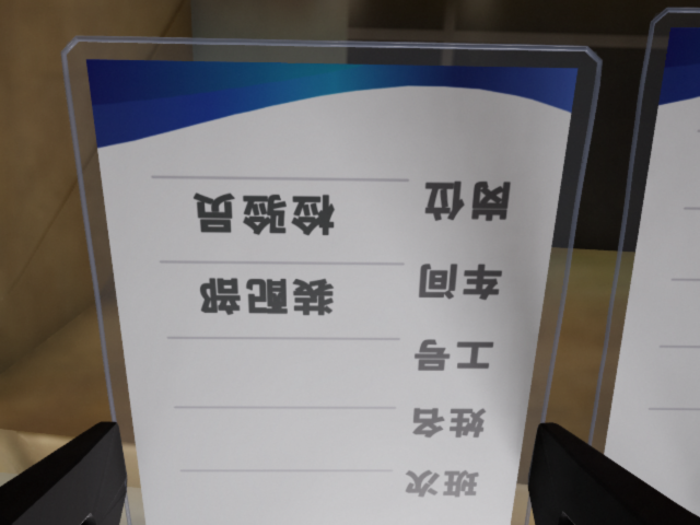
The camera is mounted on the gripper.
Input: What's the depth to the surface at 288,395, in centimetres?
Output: 10.7cm
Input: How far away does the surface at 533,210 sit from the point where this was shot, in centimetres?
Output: 9.6cm
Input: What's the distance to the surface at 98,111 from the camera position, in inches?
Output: 3.5in
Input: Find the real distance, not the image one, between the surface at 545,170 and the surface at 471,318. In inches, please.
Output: 1.0in
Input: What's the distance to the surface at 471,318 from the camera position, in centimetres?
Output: 10.2cm
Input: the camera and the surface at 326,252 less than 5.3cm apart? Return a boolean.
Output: false
